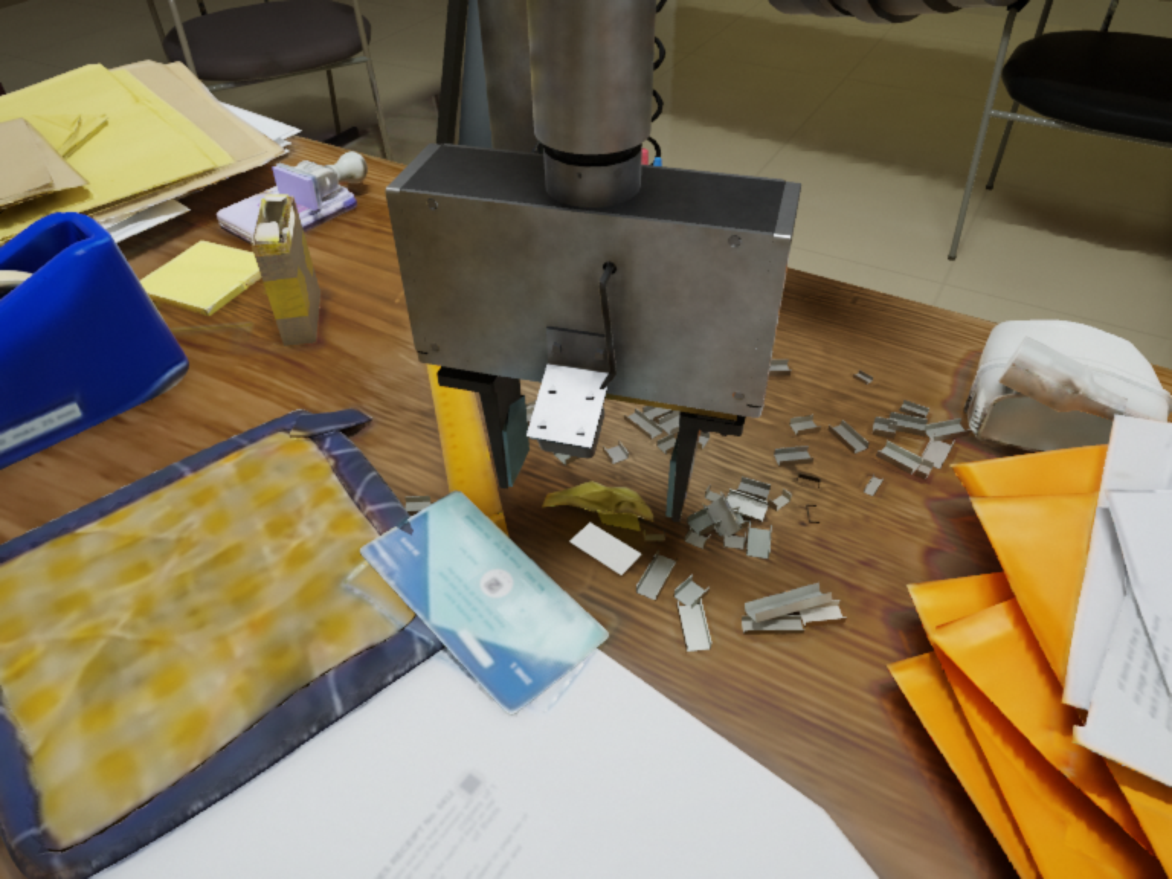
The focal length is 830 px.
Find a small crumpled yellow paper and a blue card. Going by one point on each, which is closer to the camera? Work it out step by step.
Small crumpled yellow paper: pixel (591, 496), depth ≈ 44.1 cm
Blue card: pixel (516, 663), depth ≈ 38.2 cm
Compare the depths: 38.2 < 44.1
Closer to the camera: blue card
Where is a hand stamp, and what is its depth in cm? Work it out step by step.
Position in the image: (348, 170)
Edges: (277, 190), (365, 175)
Apparent span = √((365 − 277)² + (190 − 175)²) = 89 px
Actual span ≈ 7.5 cm
Depth = focal length × actual span / apparent span = 830 × 7.5 / 89 = 69.9 cm
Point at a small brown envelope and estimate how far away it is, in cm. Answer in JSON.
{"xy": [55, 164], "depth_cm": 67.6}
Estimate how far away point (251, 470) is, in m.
0.469
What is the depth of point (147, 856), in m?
0.326
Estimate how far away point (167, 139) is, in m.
0.729
